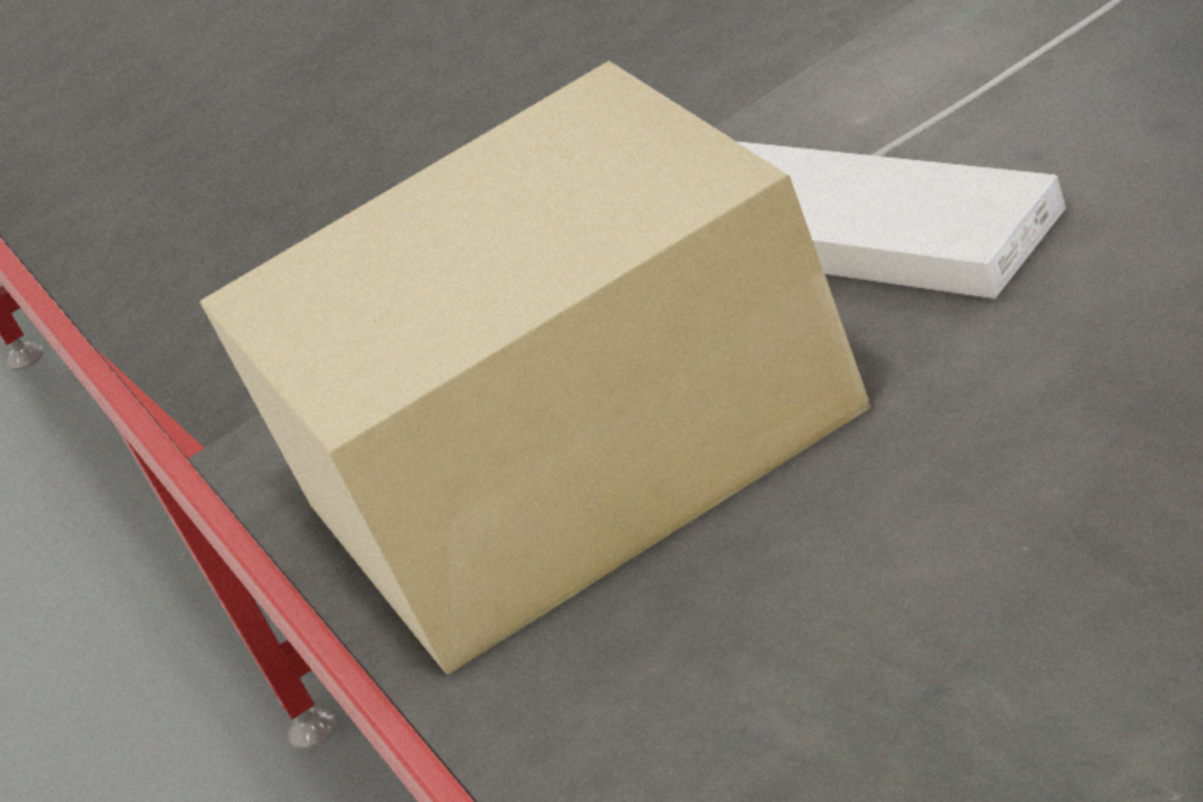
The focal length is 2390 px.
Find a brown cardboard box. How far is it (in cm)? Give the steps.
Location: (496, 465)
Edges: (306, 498), (801, 206)
Apparent size = √((801 − 306)² + (498 − 206)²) = 575 px
True size ≈ 55.7 cm
Distance from the camera = focal length × true size ÷ apparent size = 2390 × 55.7 ÷ 575 = 231.5 cm
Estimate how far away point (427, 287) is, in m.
2.224
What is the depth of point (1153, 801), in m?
1.820
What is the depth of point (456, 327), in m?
2.151
